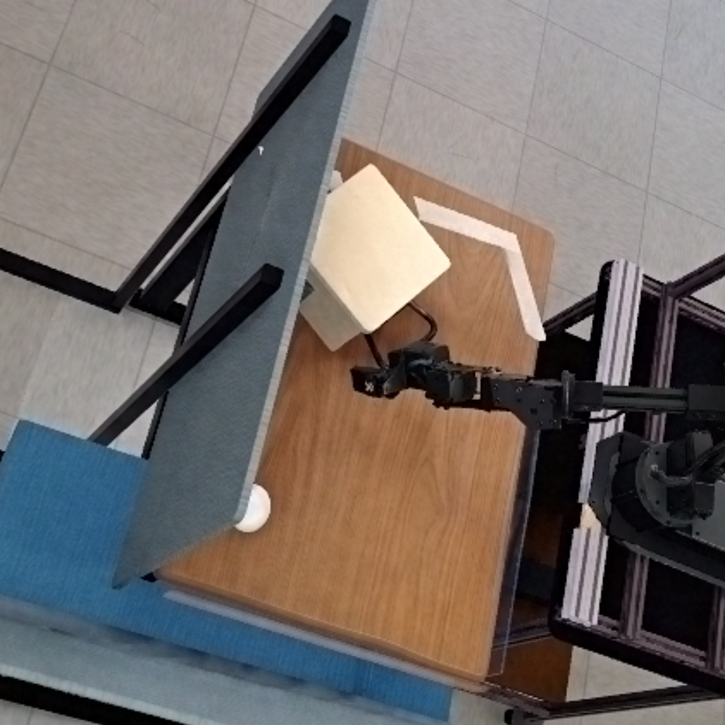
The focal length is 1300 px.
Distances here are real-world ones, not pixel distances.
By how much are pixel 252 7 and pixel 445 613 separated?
1382 millimetres

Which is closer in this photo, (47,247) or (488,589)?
(488,589)

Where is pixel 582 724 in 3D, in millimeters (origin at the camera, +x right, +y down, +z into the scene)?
(383, 626, 2290)

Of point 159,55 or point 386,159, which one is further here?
point 159,55

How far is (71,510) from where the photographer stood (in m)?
1.53

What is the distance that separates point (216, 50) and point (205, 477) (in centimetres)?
132.9

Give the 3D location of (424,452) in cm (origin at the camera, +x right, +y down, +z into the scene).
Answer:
(7.3, 10.5, 153.7)

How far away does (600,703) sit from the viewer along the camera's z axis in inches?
78.15

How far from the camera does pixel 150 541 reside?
4.438ft

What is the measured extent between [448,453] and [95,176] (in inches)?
37.44

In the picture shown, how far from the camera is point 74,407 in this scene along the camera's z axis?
2.07 meters

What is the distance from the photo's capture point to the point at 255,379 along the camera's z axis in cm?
120.6

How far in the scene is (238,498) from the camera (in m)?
1.12

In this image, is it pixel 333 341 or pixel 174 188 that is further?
pixel 174 188

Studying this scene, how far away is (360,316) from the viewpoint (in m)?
1.44

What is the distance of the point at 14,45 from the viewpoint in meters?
2.21

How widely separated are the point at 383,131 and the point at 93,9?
58.0cm

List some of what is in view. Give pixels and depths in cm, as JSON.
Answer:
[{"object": "cream drawer box", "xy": [383, 240], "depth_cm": 147.8}]
